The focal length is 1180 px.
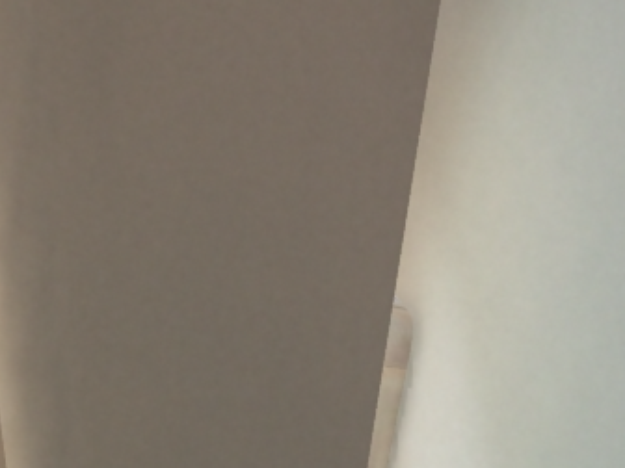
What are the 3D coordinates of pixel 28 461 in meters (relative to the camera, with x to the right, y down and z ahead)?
(-0.016, 0.013, 0.067)

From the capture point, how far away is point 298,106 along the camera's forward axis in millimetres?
50

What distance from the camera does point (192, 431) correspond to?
0.06m

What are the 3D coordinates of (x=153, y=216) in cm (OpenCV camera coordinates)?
(-0.7, -0.1, 5.4)

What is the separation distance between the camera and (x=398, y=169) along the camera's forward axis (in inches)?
2.03

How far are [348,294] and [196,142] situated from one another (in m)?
0.01

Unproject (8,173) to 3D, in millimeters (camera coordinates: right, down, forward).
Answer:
(-14, -3, 54)

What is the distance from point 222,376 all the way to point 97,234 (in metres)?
0.01

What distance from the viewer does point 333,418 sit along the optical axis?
0.199ft

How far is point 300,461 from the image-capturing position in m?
0.06

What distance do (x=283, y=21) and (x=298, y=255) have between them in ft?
0.04

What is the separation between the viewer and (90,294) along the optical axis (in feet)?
0.19

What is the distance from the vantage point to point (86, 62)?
0.05m

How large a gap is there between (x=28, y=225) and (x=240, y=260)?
10 mm

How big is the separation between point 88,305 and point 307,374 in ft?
0.04

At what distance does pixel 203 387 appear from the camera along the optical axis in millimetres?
60

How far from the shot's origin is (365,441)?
0.06 meters
